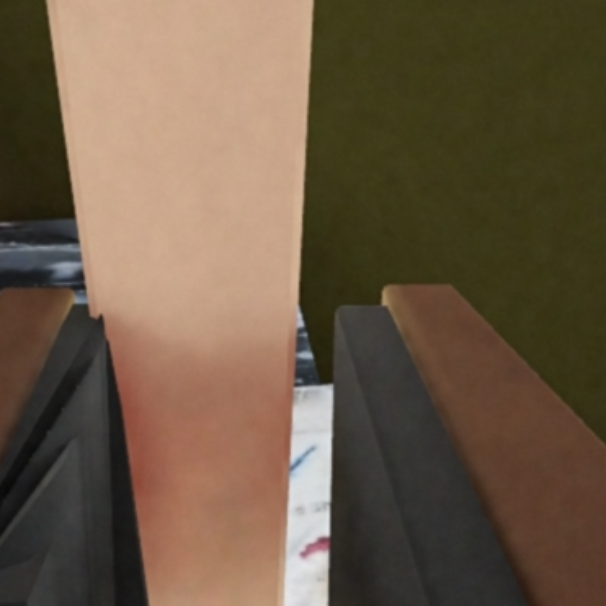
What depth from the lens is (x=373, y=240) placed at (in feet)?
2.134

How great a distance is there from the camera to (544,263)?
68.3cm

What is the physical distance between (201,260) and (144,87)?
11 millimetres

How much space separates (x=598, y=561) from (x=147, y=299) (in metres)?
0.030

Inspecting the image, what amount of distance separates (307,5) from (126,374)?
2.5 cm

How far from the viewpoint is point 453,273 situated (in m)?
0.675

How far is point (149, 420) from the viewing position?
60 millimetres

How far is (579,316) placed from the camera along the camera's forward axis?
2.341ft

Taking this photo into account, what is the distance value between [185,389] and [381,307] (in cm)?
1.3

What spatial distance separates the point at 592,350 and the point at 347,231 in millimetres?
222

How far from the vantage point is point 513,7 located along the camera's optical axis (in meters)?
0.579

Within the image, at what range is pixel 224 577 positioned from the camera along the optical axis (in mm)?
72

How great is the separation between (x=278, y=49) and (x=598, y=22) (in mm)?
598

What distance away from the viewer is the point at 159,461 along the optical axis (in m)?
0.063

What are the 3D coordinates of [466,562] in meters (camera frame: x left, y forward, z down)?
(-0.005, 0.033, 0.009)

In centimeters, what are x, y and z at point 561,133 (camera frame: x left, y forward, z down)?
(-16.4, 63.0, -10.8)

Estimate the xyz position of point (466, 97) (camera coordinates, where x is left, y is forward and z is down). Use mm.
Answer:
(-100, 606, -126)

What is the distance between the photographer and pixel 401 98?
23.59 inches
